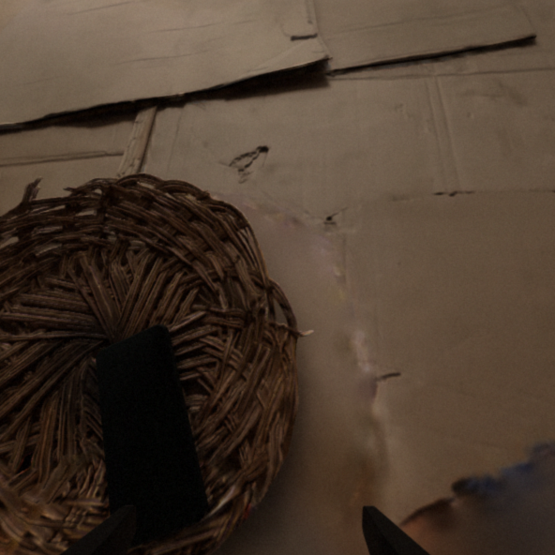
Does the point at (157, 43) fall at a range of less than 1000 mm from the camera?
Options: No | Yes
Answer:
Yes
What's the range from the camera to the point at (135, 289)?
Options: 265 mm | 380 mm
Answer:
265 mm
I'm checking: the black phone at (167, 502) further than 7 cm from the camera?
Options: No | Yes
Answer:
Yes
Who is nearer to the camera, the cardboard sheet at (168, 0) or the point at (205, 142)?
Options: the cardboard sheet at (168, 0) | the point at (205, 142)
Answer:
the point at (205, 142)
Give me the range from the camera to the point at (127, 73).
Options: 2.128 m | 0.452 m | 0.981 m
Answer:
0.452 m
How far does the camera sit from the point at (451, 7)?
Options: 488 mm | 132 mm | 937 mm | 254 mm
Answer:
488 mm
